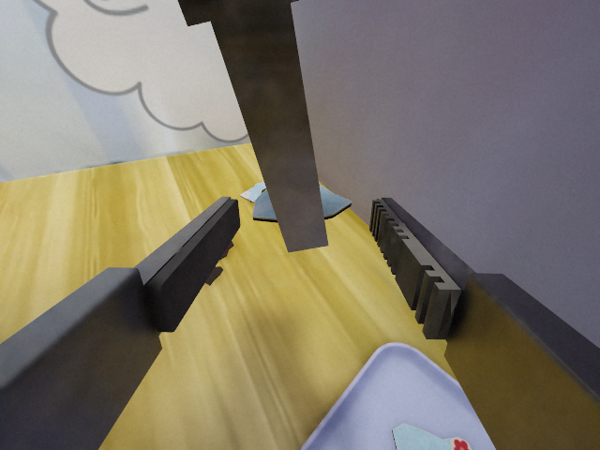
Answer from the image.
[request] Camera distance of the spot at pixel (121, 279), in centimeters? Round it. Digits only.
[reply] 4
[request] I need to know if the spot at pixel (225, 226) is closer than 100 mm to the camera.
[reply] yes
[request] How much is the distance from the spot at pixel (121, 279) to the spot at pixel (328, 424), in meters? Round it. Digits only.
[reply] 0.21
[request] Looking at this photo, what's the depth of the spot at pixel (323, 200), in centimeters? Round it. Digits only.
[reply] 9
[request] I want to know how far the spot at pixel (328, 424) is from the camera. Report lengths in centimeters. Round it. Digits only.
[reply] 19
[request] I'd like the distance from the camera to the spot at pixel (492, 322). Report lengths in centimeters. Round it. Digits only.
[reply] 4
